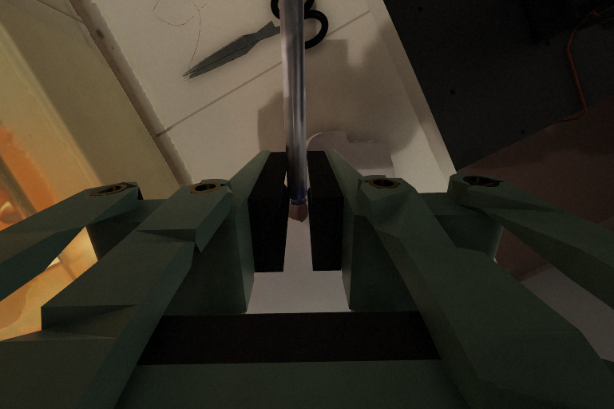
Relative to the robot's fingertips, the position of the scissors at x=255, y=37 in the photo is higher.
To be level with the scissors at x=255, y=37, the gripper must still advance 9.7 centimeters.
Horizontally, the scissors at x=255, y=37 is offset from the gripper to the left.
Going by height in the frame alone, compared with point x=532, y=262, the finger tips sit higher.
